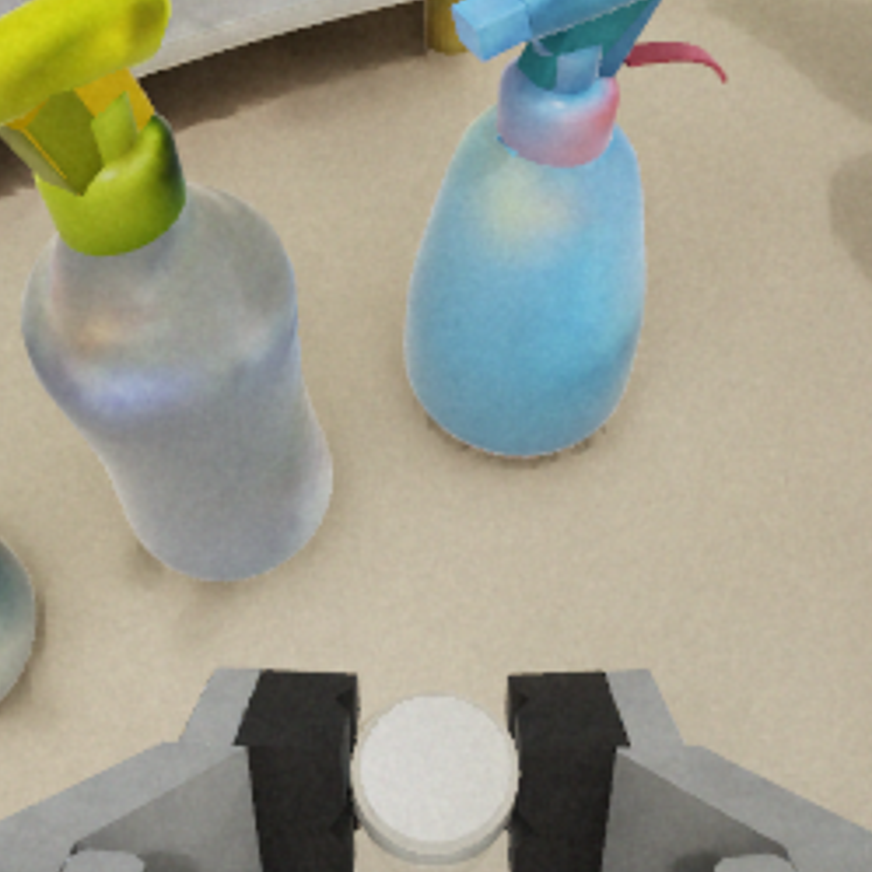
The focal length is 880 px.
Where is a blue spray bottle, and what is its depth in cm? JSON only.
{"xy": [488, 372], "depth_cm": 27.5}
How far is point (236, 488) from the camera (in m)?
0.249
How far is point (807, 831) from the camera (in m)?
0.056
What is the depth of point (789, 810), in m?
0.060
